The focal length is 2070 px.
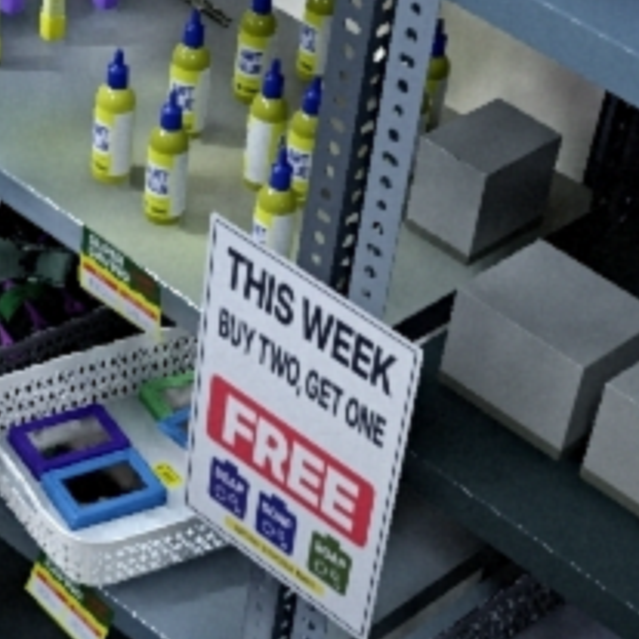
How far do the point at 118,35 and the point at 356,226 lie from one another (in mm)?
506

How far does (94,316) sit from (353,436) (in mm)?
665

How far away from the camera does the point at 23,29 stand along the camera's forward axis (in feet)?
6.29

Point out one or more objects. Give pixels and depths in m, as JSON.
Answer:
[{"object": "purple mirror", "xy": [60, 433], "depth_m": 2.051}, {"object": "white basket", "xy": [100, 563], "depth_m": 1.875}, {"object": "blue mirror", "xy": [103, 492], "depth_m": 1.988}]

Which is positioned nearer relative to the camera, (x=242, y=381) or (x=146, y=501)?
(x=242, y=381)

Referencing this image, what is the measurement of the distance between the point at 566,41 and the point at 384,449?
368mm

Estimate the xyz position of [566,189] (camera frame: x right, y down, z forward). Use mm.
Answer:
(215, -112, 1825)

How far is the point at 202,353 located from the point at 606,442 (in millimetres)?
332

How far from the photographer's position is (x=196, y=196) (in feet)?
5.72

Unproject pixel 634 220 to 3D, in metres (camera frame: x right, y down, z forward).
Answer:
(0.271, -0.084, 1.801)

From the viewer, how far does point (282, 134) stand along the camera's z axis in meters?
1.73

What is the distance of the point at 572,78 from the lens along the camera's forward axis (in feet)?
5.93

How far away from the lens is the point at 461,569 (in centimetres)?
200.2

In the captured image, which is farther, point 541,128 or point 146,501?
point 146,501

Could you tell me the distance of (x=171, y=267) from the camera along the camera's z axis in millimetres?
1664

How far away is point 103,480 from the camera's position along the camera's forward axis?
6.569 feet

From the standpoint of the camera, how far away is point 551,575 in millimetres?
1471
